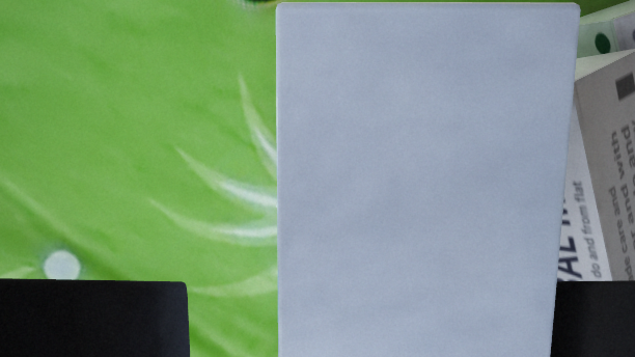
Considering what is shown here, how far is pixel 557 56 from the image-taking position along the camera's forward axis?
0.209 ft

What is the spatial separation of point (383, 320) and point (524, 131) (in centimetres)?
2.7

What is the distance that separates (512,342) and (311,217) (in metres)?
0.03

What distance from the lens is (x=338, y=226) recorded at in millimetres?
68

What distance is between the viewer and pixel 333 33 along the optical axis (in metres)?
0.06

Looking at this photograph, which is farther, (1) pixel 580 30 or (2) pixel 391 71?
(1) pixel 580 30

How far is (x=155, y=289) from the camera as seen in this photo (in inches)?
2.75

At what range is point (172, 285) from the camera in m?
0.08

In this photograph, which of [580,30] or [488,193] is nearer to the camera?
[488,193]

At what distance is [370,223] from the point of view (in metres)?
0.07

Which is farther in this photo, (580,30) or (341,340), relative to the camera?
(580,30)

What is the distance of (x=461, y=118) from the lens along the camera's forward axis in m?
0.07

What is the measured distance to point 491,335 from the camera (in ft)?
0.23

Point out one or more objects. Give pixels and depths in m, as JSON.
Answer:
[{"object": "large white carton", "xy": [389, 232], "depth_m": 0.068}]

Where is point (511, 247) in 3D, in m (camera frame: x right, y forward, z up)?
(0.022, 0.068, -0.008)

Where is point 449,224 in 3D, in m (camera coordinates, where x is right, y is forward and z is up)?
(0.015, 0.067, -0.005)
